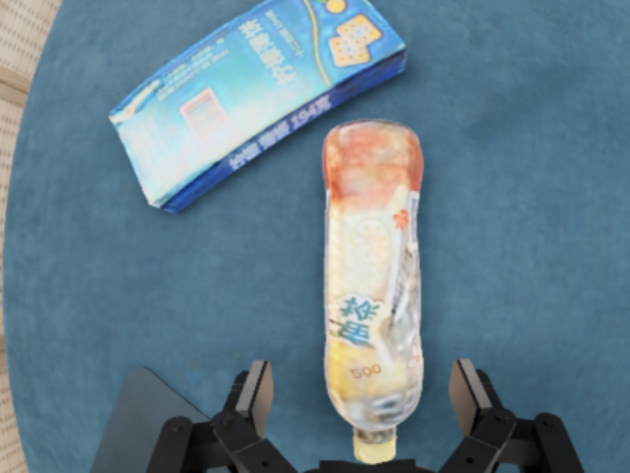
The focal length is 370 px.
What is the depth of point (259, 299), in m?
0.27
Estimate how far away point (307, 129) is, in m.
0.27
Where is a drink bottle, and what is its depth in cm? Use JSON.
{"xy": [360, 172], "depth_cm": 20.5}
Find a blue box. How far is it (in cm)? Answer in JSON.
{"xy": [241, 85], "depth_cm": 23.2}
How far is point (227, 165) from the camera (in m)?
0.25
